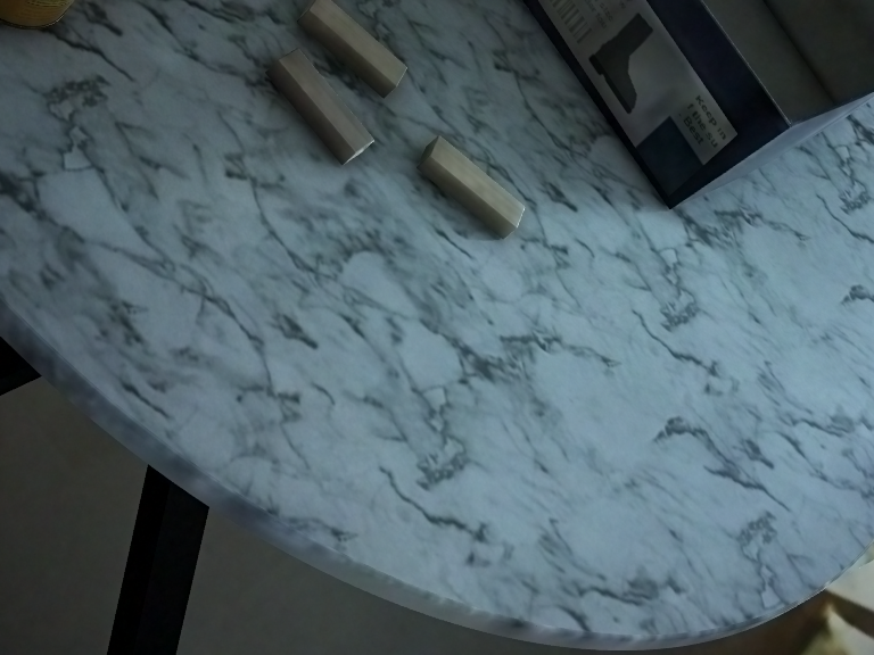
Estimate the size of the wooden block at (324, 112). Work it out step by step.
Real span ≈ 7.7 cm
Endpoints: (280, 58), (359, 154)
Span in the image = √((359 - 280)² + (154 - 58)²) = 124 px
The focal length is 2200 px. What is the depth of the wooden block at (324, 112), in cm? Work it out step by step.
Depth = focal length · real span / span in the image = 2200 · 7.7 / 124 = 136.6 cm
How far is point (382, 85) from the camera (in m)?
1.43
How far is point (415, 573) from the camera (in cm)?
123.1
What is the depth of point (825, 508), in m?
1.51
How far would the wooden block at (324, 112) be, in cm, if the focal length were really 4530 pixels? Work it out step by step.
Depth = focal length · real span / span in the image = 4530 · 7.7 / 124 = 281.3 cm
